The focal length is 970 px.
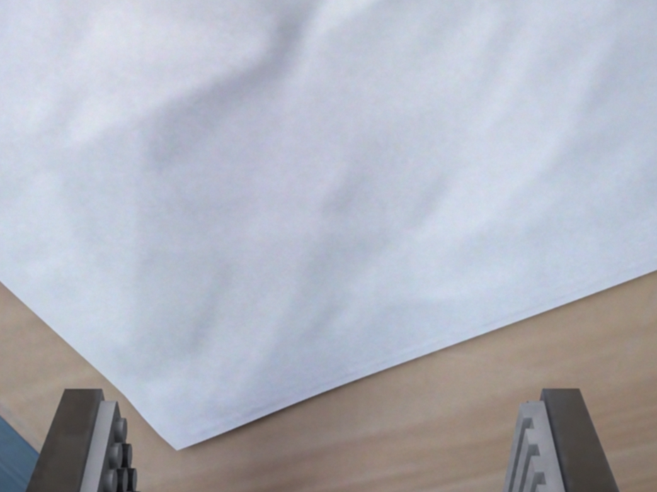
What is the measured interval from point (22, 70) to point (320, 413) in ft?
0.46

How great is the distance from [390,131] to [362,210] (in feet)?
0.08

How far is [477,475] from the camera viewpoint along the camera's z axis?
0.32 m

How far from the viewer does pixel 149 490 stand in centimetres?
32.9

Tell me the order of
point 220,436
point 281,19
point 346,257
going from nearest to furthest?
point 281,19
point 346,257
point 220,436

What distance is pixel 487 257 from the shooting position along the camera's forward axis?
26.0cm

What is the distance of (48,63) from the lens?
222mm

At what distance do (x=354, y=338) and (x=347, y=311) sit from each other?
11 millimetres

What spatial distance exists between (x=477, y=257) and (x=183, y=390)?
0.323 ft

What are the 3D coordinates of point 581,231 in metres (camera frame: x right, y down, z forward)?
(0.066, -0.004, 0.254)

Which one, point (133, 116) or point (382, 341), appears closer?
point (133, 116)

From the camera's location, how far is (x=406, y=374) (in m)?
0.29

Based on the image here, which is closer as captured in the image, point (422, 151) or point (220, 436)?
point (422, 151)

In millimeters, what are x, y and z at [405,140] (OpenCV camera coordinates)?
(19, -26, 236)

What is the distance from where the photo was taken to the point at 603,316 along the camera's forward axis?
0.28 metres

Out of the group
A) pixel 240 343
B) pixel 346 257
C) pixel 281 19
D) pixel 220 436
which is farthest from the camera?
pixel 220 436

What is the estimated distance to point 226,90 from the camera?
22.7 centimetres

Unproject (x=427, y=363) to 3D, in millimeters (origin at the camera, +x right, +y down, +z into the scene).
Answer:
(29, 35, 289)

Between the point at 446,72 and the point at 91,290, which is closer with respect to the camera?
the point at 446,72

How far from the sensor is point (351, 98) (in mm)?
228

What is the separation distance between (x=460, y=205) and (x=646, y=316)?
0.230 ft

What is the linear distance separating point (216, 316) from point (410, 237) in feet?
0.20

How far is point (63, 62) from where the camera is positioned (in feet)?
0.73
